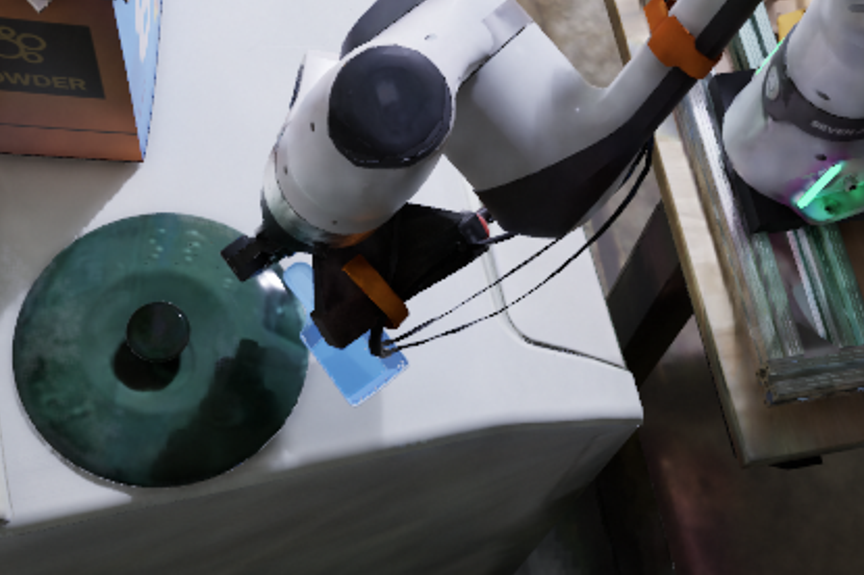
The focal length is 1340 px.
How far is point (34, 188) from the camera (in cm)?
117.3
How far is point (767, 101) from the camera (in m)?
1.241
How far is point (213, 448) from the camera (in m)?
1.097
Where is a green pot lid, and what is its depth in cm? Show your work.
Location: (202, 392)
Endpoints: (161, 213), (161, 487)
Span in the image = 487 - 213 = 274 px
Actual span ≈ 24.3 cm
Depth = focal length · actual span / span in the image = 1340 · 24.3 / 274 = 118.8 cm
